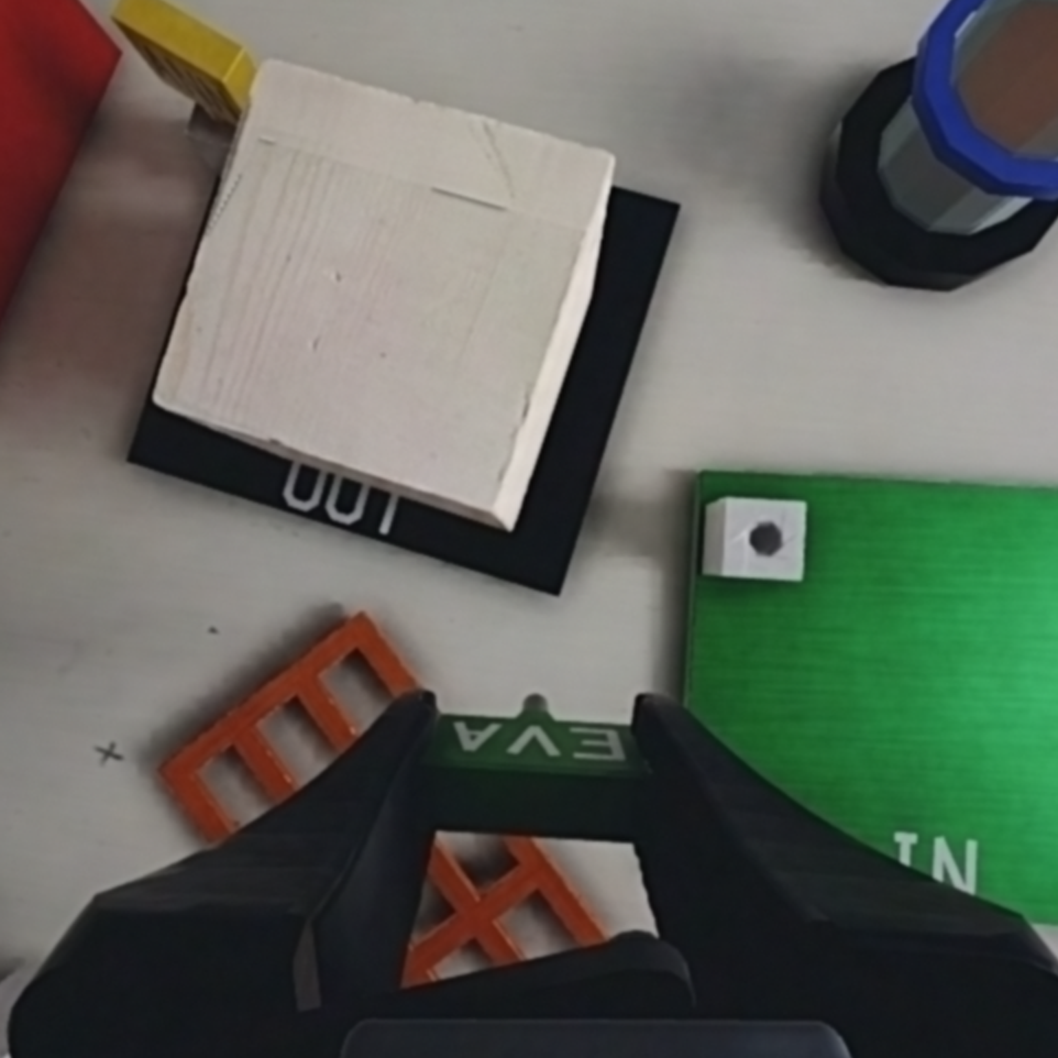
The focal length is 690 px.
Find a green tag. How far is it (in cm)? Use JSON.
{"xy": [488, 789], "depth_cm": 10.2}
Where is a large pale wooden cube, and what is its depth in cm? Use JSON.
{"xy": [321, 261], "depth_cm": 14.7}
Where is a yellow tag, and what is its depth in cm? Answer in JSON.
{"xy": [217, 83], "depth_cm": 17.7}
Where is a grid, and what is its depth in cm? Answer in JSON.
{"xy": [323, 712], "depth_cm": 22.0}
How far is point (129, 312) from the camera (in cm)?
23.9
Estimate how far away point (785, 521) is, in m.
0.19
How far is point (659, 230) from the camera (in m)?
0.22
